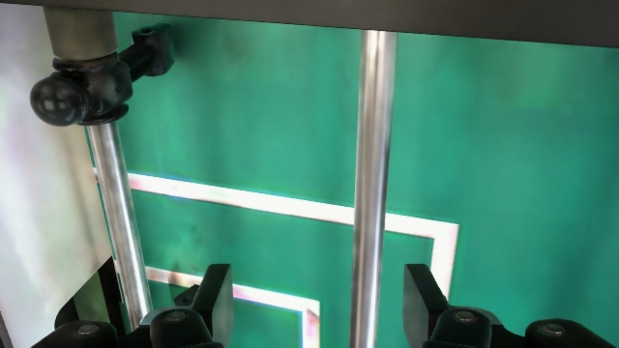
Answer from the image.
- d(the foosball rod seen at (90, 46), the spot at (579, 244)): 29.4 cm
- the foosball rod seen at (90, 46) depth: 27.1 cm
- the spot at (411, 14) z distance from camera: 19.7 cm
- the spot at (277, 90) depth value: 35.0 cm
- spatial distance the spot at (277, 90) to the spot at (411, 14): 16.3 cm
- farther from lens, the spot at (412, 269) or the spot at (579, 244): The spot at (579, 244)
- the spot at (428, 108) → the spot at (412, 269) length: 17.6 cm
